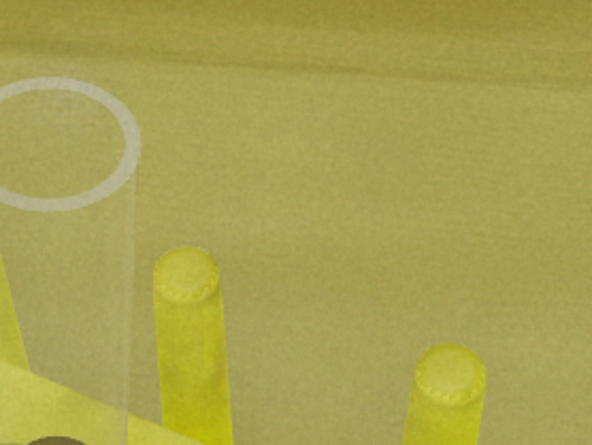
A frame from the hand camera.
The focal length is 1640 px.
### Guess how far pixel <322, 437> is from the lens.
26.8cm.

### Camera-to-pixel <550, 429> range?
27.0cm.

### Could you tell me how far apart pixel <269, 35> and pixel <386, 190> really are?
4.4cm.

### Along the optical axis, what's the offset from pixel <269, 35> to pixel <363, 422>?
-5.2cm.

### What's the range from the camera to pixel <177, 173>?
30.1cm.

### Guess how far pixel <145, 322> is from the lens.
28.1cm.

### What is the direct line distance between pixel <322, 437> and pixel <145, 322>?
3.7cm.

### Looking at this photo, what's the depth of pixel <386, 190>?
29.9cm.

